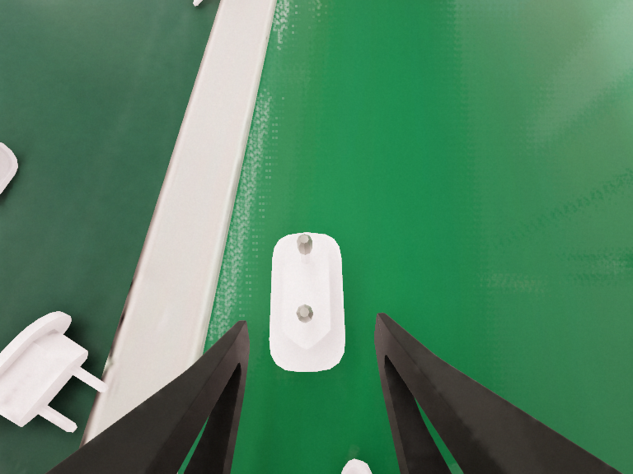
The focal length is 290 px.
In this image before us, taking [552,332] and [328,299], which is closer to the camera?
[328,299]

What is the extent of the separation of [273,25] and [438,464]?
27.4 cm

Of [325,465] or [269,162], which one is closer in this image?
[325,465]

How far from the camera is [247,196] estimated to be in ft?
0.550

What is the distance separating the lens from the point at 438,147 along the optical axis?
0.604ft

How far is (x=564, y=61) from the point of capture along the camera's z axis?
216mm

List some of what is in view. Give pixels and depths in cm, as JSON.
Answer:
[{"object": "white charger", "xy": [342, 347], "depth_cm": 9.7}]

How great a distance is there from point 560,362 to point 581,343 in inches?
0.63

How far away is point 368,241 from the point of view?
16.0 cm

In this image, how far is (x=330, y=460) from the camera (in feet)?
0.407

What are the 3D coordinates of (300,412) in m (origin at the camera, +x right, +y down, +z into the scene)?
(-0.007, 0.080, 0.130)

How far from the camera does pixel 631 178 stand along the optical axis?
0.180m

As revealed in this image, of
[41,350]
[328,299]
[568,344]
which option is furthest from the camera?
[568,344]

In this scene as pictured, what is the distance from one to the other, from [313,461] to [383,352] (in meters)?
0.068

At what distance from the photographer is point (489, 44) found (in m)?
0.219

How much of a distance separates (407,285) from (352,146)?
0.093 metres

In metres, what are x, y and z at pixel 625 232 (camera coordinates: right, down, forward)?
(0.181, -0.003, 0.167)

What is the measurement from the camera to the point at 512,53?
0.711ft
